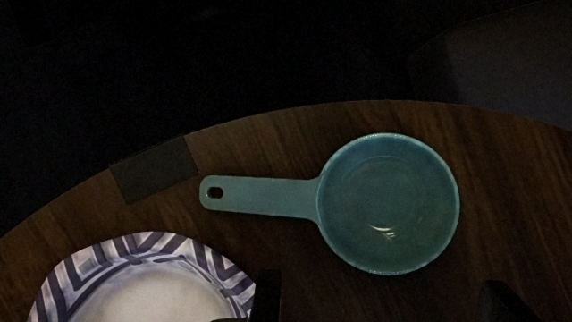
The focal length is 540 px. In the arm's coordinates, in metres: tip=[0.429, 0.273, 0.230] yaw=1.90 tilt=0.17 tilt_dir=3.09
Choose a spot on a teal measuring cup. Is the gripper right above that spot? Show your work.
Teal measuring cup: pixel (357, 205)
Spot straight below the gripper: (315, 219)
Gap right in the picture: about 0.030 m
Gap up in the picture: about 0.007 m
Picture right, in the arm's axes = (cos(yaw), sin(yaw)) = (cos(1.90), sin(1.90)) = (-0.323, 0.946)
Picture up, in the arm's axes = (-sin(yaw), cos(yaw)) = (-0.946, -0.323)
Move = gap right * picture right + gap up * picture up = 0.030 * (-0.323, 0.946) + 0.007 * (-0.946, -0.323) = (-0.016, 0.026) m
Target = tip + move = (0.429, 0.273) + (-0.016, 0.026) = (0.413, 0.299) m
Distance to move = sqrt((-0.016)^2 + 0.026^2) = 0.031 m
Lined up (within 0.02 m)? 0.031 >= 0.02, so no
